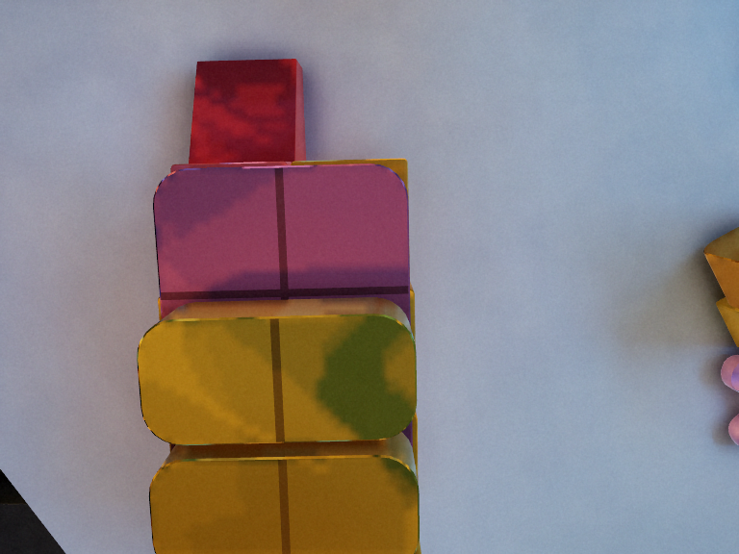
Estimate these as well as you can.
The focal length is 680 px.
- Find the distance between the pink brick located at (205,208) and the camera.
A: 11.1 inches B: 2.0 inches C: 6.2 inches D: 3.5 inches
- C
- what is distance between the spot at (260,486) and the pink brick located at (205,208)
A: 4.0 inches B: 2.5 inches C: 1.6 inches
- B
- how far away is the spot at (125,439) from the camera in this shot
A: 9.8 inches B: 1.2 inches C: 4.9 inches D: 2.5 inches
- A
- Where along the depth axis is the spot at (134,251), counting from the camera?
A: 9.4 inches B: 18.5 inches C: 71.5 inches D: 36.3 inches
- A
- I'm wondering how far the spot at (468,212) is from the spot at (134,251).
A: 2.4 inches B: 4.6 inches C: 3.3 inches D: 1.7 inches
- B
- The spot at (260,486) is how far from the camera?
A: 8.9 inches B: 5.9 inches C: 3.9 inches D: 2.6 inches
- B
- Quick one: depth of the spot at (639,389)?
A: 9.7 inches B: 14.9 inches C: 22.8 inches
- A
- The spot at (639,389) and the spot at (125,439): distance?
A: 4.8 inches B: 11.4 inches C: 7.4 inches
- C
